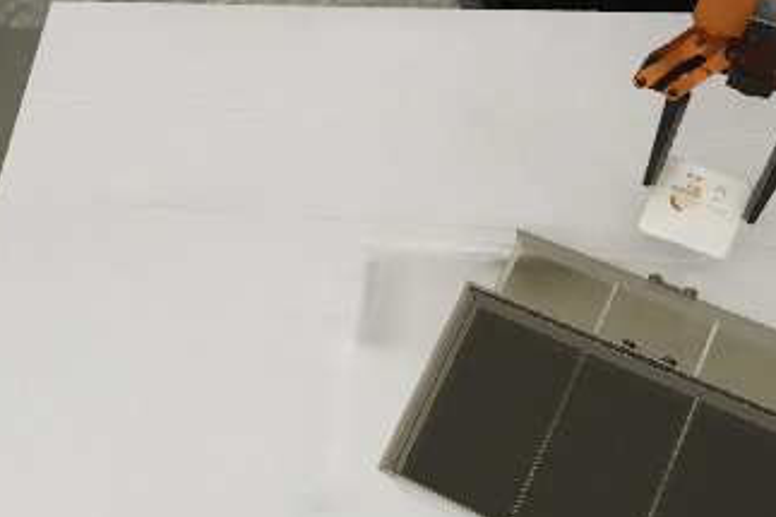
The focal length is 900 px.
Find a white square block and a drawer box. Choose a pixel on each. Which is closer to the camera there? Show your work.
White square block: pixel (676, 210), depth ≈ 57.8 cm
Drawer box: pixel (659, 508), depth ≈ 49.6 cm
Depths: 49.6 < 57.8
Closer to the camera: drawer box
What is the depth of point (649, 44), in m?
0.706
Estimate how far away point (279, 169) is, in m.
0.723
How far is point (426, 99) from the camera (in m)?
0.722
